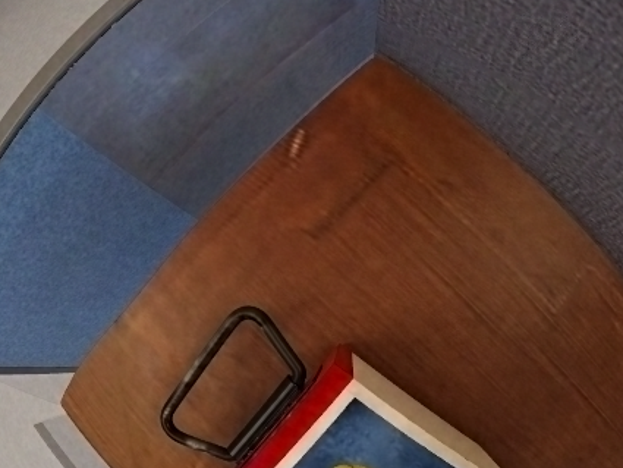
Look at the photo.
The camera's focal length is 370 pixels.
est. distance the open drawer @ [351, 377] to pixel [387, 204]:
5.2 inches.
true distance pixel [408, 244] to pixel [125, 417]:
9.7 inches.
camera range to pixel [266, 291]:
9.5 inches.
